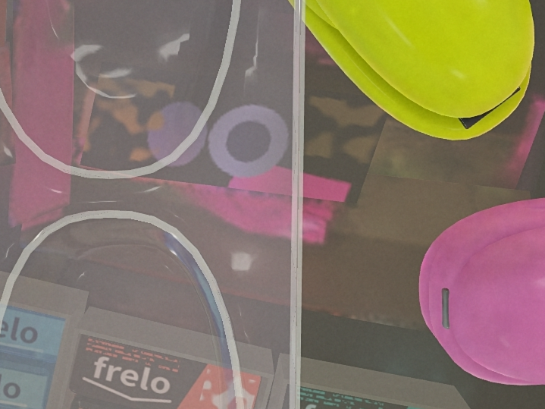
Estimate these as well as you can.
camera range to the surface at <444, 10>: 11 cm.
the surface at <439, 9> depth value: 11 cm.
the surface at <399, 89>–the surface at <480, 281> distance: 3 cm.
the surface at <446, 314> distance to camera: 12 cm.
